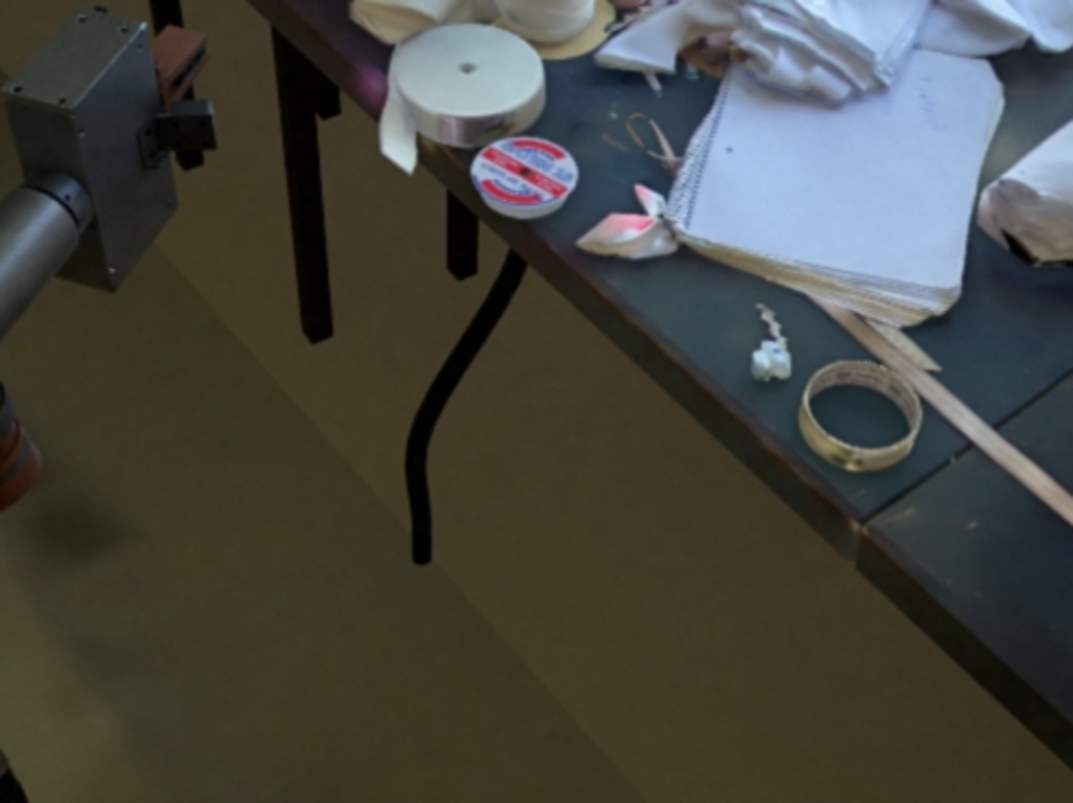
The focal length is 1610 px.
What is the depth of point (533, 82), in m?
1.29
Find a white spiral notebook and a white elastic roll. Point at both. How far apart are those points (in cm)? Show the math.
White spiral notebook: at (813, 182), depth ≈ 125.3 cm
White elastic roll: at (493, 106), depth ≈ 126.5 cm
Offset across the image ≈ 25.7 cm
Depth offset = 126.5 − 125.3 = 1.2 cm
Straight-line distance = √(offset across the image² + depth offset²) = √(25.7² + 1.2²) = 25.7 cm
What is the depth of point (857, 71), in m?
1.33
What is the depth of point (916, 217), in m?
1.23
